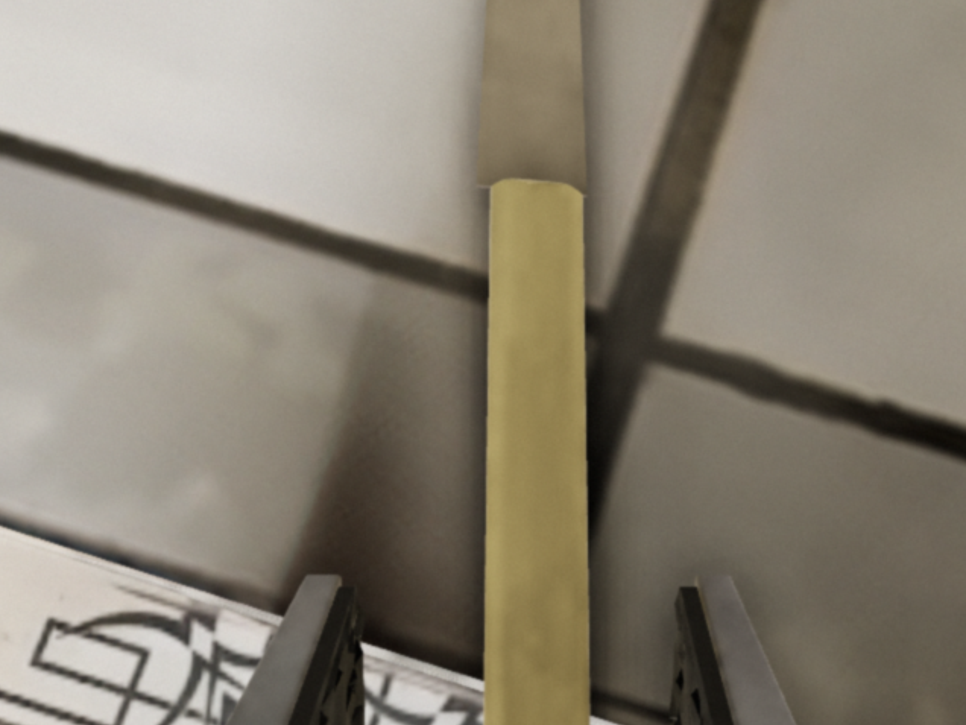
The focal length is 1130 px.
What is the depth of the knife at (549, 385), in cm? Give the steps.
Real span ≈ 1.3 cm
Endpoints: (487, 386), (584, 385)
Apparent span = √((584 − 487)² + (386 − 385)²) = 97 px
Distance = focal length × real span ÷ apparent span = 1130 × 1.3 ÷ 97 = 15.1 cm
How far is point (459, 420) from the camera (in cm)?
16.0
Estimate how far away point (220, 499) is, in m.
0.16
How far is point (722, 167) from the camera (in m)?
0.17
